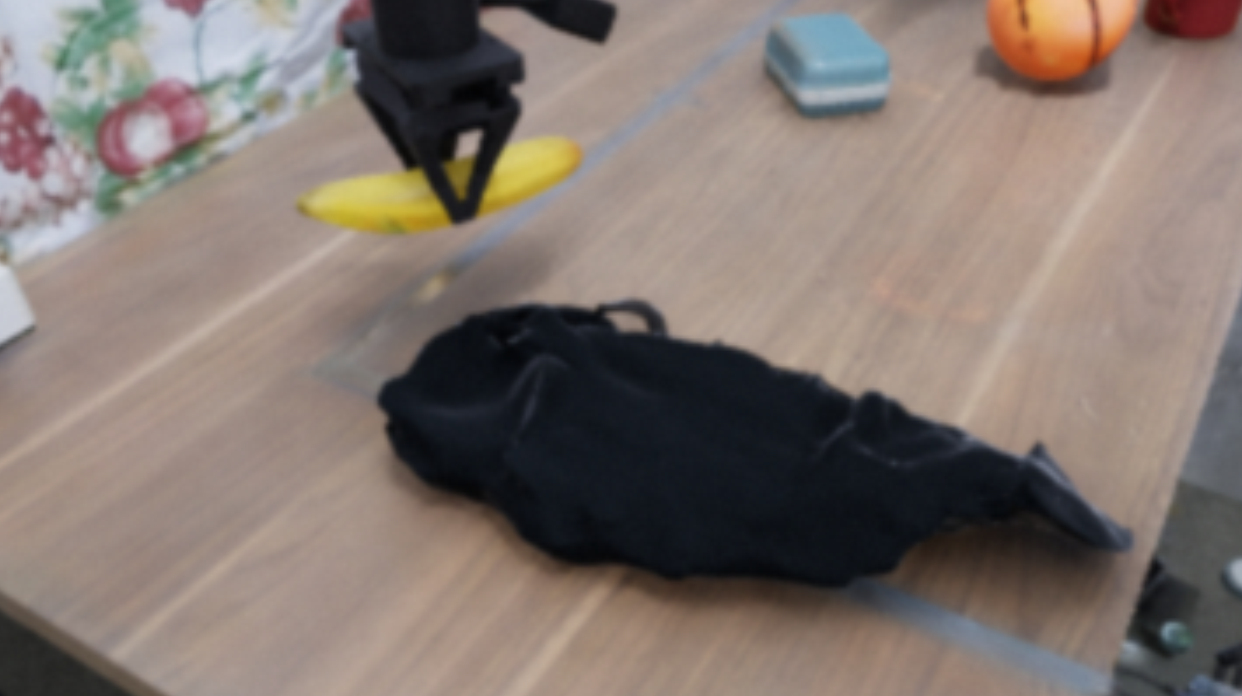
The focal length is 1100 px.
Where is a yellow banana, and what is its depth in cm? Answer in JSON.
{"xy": [365, 197], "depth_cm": 62.5}
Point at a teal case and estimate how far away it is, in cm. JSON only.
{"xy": [830, 71], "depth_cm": 88.4}
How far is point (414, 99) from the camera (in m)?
0.556
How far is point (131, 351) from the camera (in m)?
0.700
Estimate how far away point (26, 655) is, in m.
1.634
